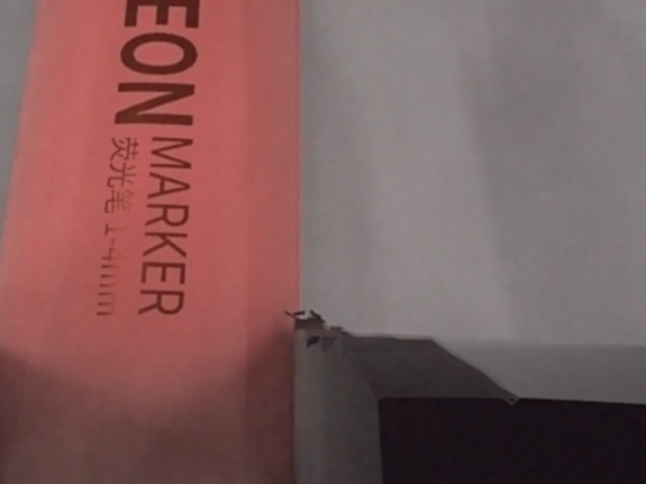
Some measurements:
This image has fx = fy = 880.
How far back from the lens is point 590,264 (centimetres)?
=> 12.8 centimetres.
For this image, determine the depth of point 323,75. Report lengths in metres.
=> 0.132 metres.
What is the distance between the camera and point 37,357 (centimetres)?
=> 6.3 centimetres.
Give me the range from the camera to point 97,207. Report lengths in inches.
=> 2.6 inches.
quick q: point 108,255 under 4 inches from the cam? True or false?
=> True.
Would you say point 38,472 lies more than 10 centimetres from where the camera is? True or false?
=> False.
